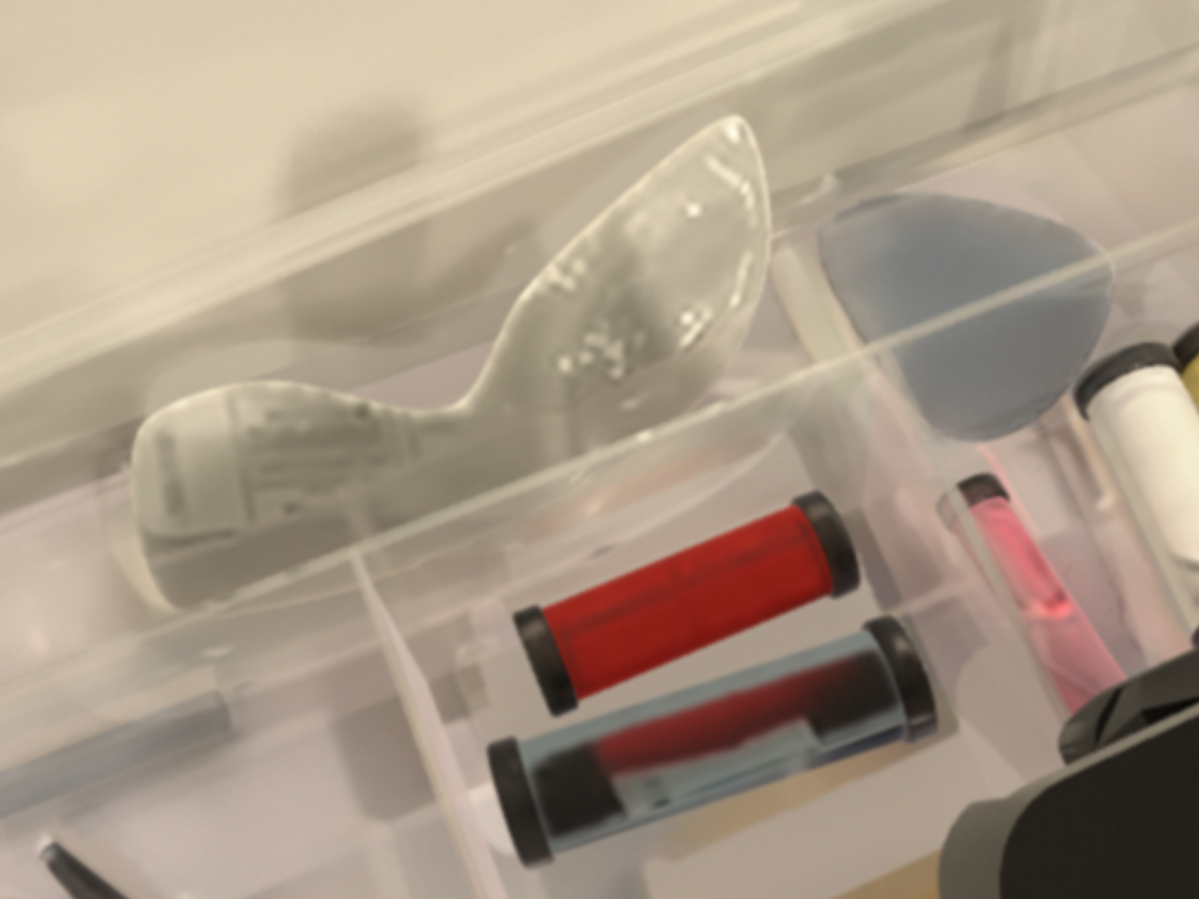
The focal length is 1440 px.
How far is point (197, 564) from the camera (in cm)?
22.2
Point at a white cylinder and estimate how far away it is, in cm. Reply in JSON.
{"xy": [1195, 485], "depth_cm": 23.4}
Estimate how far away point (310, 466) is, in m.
0.222
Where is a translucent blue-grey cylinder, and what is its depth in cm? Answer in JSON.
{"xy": [636, 777], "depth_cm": 21.7}
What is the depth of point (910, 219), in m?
0.270
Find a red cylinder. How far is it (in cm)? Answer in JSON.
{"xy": [595, 636], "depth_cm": 23.0}
